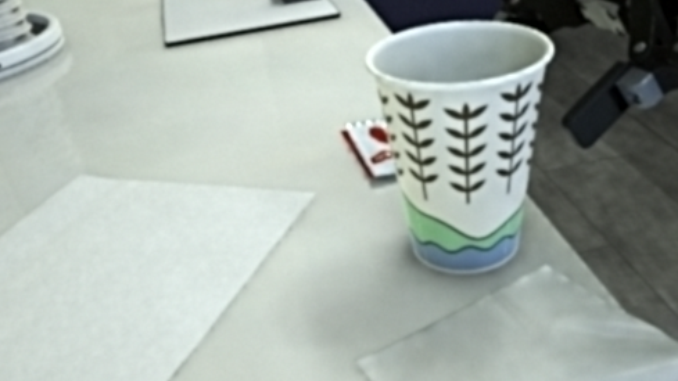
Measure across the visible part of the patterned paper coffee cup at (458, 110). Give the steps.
Real span: about 13.4 cm
Edge pixels: (458, 22), (458, 272)
Span in the image = 272 - 22 = 250 px
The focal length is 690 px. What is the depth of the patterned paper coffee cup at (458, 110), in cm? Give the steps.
Depth = focal length * real span / span in the image = 690 * 13.4 / 250 = 37.0 cm
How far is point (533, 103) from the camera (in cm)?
32.3
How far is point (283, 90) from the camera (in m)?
0.620
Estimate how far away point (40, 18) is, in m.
0.830
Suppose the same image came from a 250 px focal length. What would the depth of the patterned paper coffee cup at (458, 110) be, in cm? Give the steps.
Depth = focal length * real span / span in the image = 250 * 13.4 / 250 = 13.4 cm
